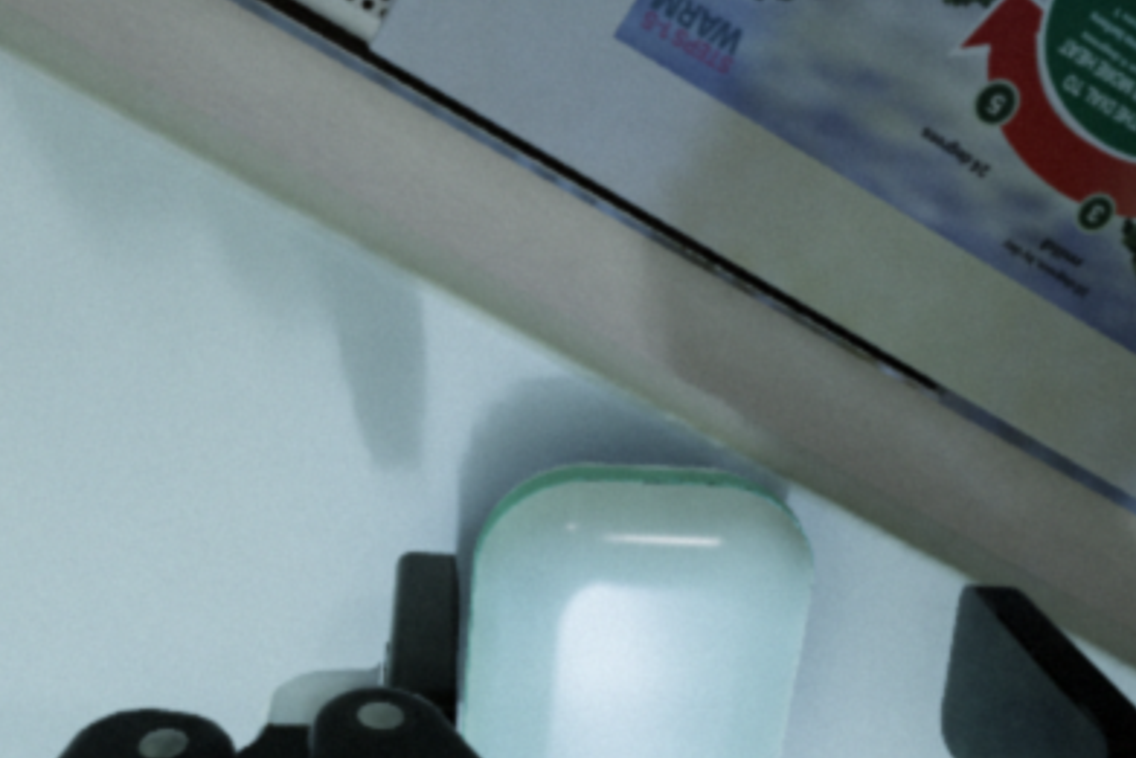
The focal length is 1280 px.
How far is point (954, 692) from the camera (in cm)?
15.8
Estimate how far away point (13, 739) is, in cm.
20.0
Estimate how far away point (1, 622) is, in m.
0.19
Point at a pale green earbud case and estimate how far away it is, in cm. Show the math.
Pixel: (585, 692)
Endpoints: (468, 648), (795, 671)
Size in the image = √((795 − 468)² + (671 − 648)²) = 328 px
Real size ≈ 4.3 cm
Depth = focal length × real size ÷ size in the image = 1280 × 4.3 ÷ 328 = 16.8 cm
